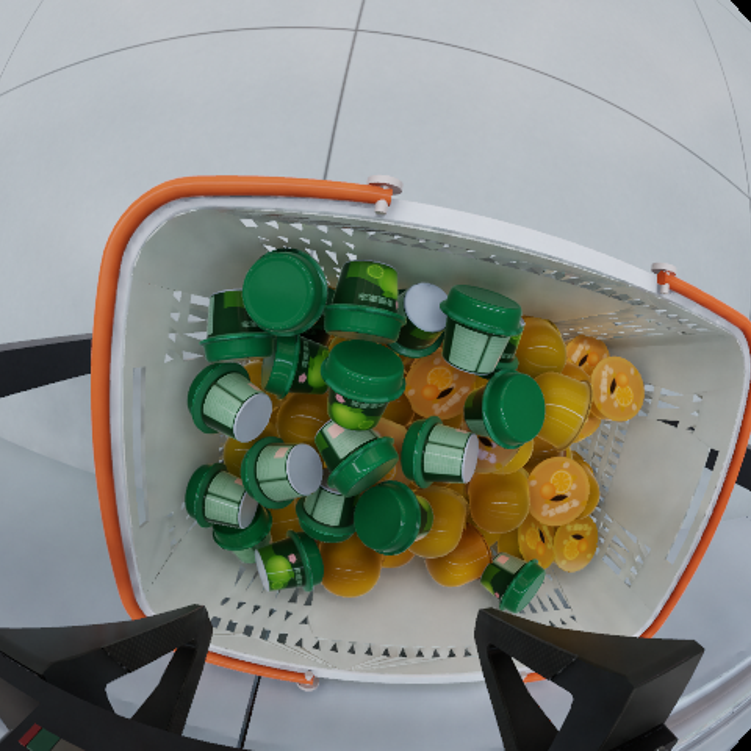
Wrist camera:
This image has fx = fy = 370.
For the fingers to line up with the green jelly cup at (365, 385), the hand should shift 0.012 meters right.
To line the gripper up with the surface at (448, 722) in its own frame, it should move 0.079 meters right and 0.182 meters down.
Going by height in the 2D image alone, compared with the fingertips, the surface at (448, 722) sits lower.
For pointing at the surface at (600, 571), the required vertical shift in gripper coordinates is down.
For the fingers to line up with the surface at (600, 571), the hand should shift 0.278 meters right.
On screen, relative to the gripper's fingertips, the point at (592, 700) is lower.
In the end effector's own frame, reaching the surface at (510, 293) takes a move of 0.124 meters right, 0.153 meters up and 0.150 meters forward.
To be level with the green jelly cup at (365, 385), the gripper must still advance 0.120 meters.
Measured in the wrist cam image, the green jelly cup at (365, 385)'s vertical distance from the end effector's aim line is 0.084 meters up.
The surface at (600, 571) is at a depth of 0.301 meters.
